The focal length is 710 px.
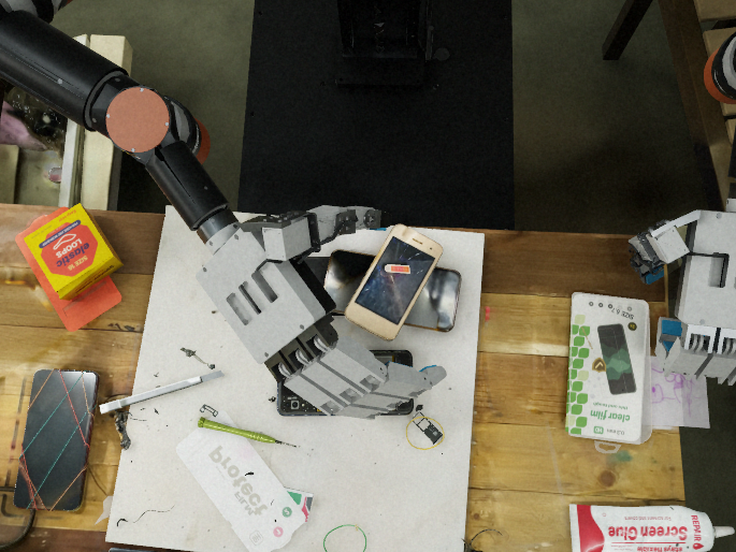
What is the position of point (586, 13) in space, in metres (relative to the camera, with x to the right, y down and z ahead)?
(0.558, -0.672, 1.812)

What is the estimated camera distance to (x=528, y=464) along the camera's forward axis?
0.823 meters

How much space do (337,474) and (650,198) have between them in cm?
119.6

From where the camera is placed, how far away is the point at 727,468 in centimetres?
152.8

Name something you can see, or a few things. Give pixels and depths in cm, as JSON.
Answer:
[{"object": "white screen protector packet", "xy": [219, 451], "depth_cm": 82.4}, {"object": "yellow rubber band box", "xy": [68, 245], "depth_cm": 86.1}, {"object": "large white board", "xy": [147, 510], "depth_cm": 81.1}, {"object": "gold phone", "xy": [377, 294], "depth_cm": 82.6}, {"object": "white glue tube", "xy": [637, 525], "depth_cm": 78.4}, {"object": "black phone", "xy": [69, 439], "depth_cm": 83.4}]

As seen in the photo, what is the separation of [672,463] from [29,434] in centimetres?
75.5

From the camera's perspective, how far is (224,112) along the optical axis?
177.3 cm

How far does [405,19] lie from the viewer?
1.281 meters

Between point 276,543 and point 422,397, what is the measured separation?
234 mm

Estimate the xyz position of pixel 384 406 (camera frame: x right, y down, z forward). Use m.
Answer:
(0.017, 0.137, 0.739)

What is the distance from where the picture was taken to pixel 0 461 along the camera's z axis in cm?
84.7

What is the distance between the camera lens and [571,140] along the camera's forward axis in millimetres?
1728

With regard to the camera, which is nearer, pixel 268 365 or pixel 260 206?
pixel 268 365

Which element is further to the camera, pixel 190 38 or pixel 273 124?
pixel 190 38

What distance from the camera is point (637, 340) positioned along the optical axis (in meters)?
0.843

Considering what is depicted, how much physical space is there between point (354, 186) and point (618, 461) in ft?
2.332

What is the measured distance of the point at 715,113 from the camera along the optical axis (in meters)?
1.134

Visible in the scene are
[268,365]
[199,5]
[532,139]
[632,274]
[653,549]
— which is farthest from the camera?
[199,5]
